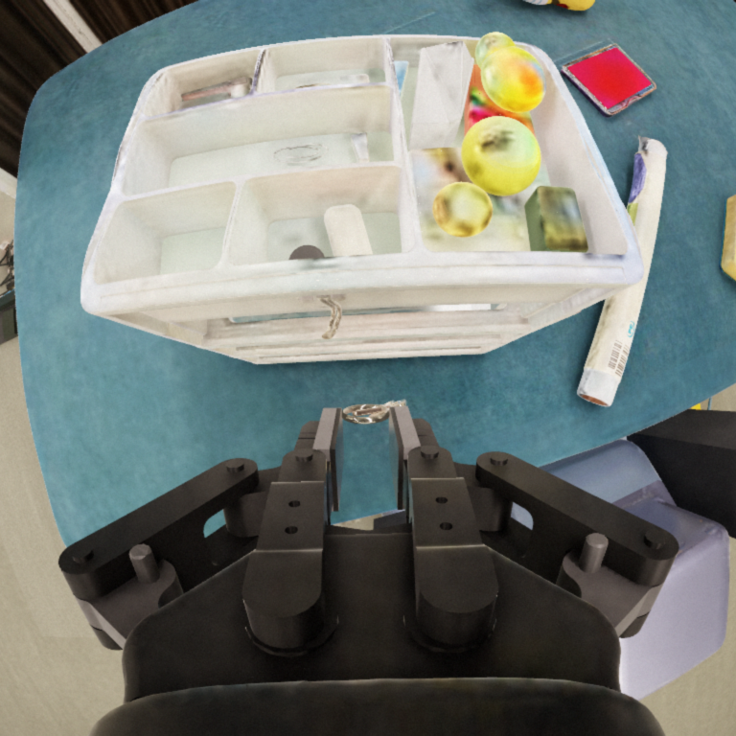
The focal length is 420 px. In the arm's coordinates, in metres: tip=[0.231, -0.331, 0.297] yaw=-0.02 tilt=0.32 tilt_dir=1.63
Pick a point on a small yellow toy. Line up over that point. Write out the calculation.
Small yellow toy: at (466, 199)
Going straight down, the gripper lands at: (371, 408)
Offset right in the image ≈ 0.040 m
Offset up in the image ≈ 0.088 m
Image right, in the arm's axes = (cos(yaw), sin(yaw)) = (cos(-0.02), sin(-0.02)) = (1.000, -0.020)
Image up, in the arm's axes = (-sin(yaw), cos(yaw)) = (0.020, 1.000)
Move = offset right * image right + offset up * image up = 0.040 * (1.000, -0.020) + 0.088 * (0.020, 1.000) = (0.042, 0.087) m
Goal = tip + move = (0.231, -0.331) + (0.042, 0.087) = (0.273, -0.244) m
Distance to move = sqrt(0.042^2 + 0.087^2) = 0.097 m
Lined up to begin with (within 0.02 m)? 0.097 >= 0.02, so no
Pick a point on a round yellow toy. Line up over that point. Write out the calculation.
Round yellow toy: at (513, 169)
Going straight down, the gripper lands at: (371, 408)
Offset right in the image ≈ 0.059 m
Offset up in the image ≈ 0.100 m
Image right, in the arm's axes = (cos(yaw), sin(yaw)) = (cos(-0.02), sin(-0.02)) = (1.000, -0.020)
Image up, in the arm's axes = (-sin(yaw), cos(yaw)) = (0.020, 1.000)
Move = offset right * image right + offset up * image up = 0.059 * (1.000, -0.020) + 0.100 * (0.020, 1.000) = (0.061, 0.099) m
Goal = tip + move = (0.231, -0.331) + (0.061, 0.099) = (0.292, -0.232) m
Distance to move = sqrt(0.061^2 + 0.099^2) = 0.116 m
Lined up to begin with (within 0.02 m)? 0.116 >= 0.02, so no
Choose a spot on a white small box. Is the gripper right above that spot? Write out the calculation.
White small box: at (446, 105)
Going straight down, the gripper lands at: (371, 408)
Offset right in the image ≈ 0.040 m
Offset up in the image ≈ 0.144 m
Image right, in the arm's axes = (cos(yaw), sin(yaw)) = (cos(-0.02), sin(-0.02)) = (1.000, -0.020)
Image up, in the arm's axes = (-sin(yaw), cos(yaw)) = (0.020, 1.000)
Move = offset right * image right + offset up * image up = 0.040 * (1.000, -0.020) + 0.144 * (0.020, 1.000) = (0.043, 0.143) m
Goal = tip + move = (0.231, -0.331) + (0.043, 0.143) = (0.274, -0.188) m
Distance to move = sqrt(0.043^2 + 0.143^2) = 0.149 m
Lined up (within 0.02 m)? 0.149 >= 0.02, so no
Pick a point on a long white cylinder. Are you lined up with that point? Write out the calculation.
Long white cylinder: at (627, 306)
Going straight down, the gripper lands at: (371, 408)
Offset right in the image ≈ 0.238 m
Offset up in the image ≈ 0.085 m
Image right, in the arm's axes = (cos(yaw), sin(yaw)) = (cos(-0.02), sin(-0.02)) = (1.000, -0.020)
Image up, in the arm's axes = (-sin(yaw), cos(yaw)) = (0.020, 1.000)
Move = offset right * image right + offset up * image up = 0.238 * (1.000, -0.020) + 0.085 * (0.020, 1.000) = (0.240, 0.080) m
Goal = tip + move = (0.231, -0.331) + (0.240, 0.080) = (0.471, -0.251) m
Distance to move = sqrt(0.240^2 + 0.080^2) = 0.253 m
Lined up (within 0.02 m)? 0.253 >= 0.02, so no
